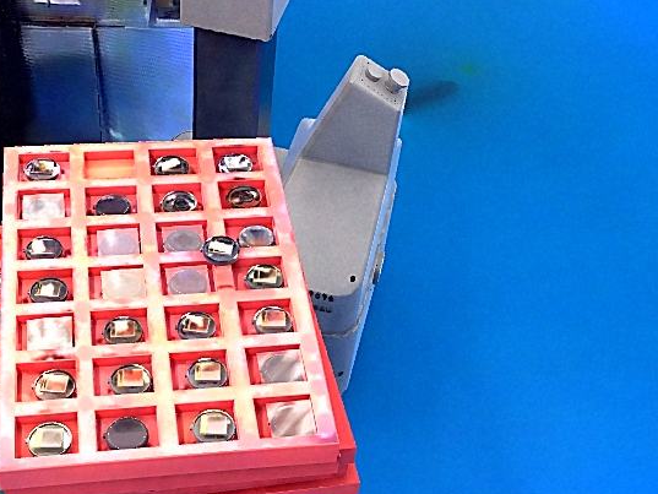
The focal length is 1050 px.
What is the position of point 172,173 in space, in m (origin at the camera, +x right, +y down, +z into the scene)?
(-0.204, -0.095, 1.362)

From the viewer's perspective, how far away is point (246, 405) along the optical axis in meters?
1.099

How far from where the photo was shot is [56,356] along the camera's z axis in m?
1.120

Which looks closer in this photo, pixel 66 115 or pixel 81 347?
pixel 81 347

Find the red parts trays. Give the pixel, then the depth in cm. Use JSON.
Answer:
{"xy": [238, 307], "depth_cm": 120.8}

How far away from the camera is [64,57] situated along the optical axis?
2239 millimetres

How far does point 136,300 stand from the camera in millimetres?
1187

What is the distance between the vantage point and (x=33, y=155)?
1.350 metres

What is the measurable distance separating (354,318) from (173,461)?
916 mm

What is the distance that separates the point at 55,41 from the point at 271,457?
140.4cm

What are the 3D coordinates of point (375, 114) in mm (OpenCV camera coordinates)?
(80, -228, 1832)

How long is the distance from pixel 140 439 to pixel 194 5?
34.64 inches

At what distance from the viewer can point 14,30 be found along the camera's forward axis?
84.04 inches

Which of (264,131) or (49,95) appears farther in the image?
(49,95)

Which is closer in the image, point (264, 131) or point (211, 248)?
point (211, 248)

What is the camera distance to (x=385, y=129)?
1.849 meters

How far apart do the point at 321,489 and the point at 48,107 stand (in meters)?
1.414

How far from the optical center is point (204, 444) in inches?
41.66
